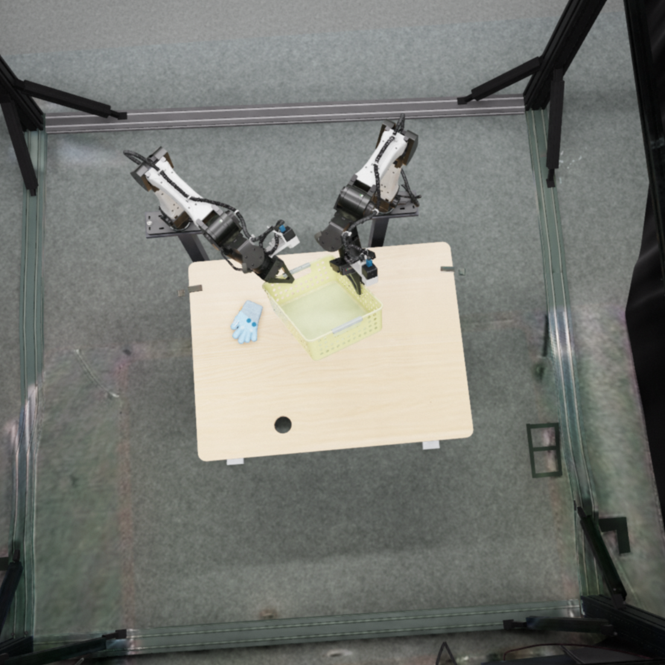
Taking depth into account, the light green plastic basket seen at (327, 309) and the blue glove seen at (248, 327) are 1.2 feet apart.
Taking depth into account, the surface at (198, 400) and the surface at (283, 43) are 5.5 feet apart.
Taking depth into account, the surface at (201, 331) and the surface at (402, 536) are 3.6 feet apart.
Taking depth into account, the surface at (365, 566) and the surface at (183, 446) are 2.6 feet apart.
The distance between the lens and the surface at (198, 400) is 7.2 feet.
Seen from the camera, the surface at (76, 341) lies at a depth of 9.3 feet.
